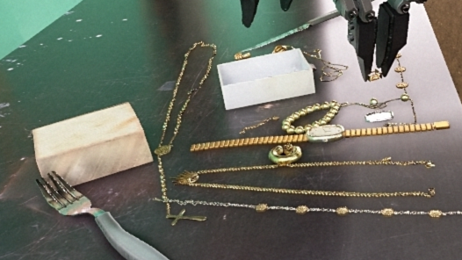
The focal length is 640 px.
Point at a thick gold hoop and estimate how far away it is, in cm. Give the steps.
Location: (276, 158)
Endpoints: (268, 153), (301, 153)
Apparent span = 301 − 268 = 33 px
Physical span ≈ 2.4 cm
Distance = focal length × physical span / apparent span = 640 × 2.4 / 33 = 46.5 cm
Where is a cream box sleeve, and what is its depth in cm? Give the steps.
Location: (95, 144)
Endpoints: (37, 162), (143, 129)
Apparent span = √((143 − 37)² + (162 − 129)²) = 111 px
Physical span ≈ 8.5 cm
Distance = focal length × physical span / apparent span = 640 × 8.5 / 111 = 49.0 cm
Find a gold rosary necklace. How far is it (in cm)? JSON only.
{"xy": [162, 148], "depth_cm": 53.7}
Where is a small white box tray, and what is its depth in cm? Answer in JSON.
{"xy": [244, 86], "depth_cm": 58.3}
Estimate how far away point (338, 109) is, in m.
0.543
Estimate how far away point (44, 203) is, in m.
0.490
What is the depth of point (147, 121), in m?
0.602
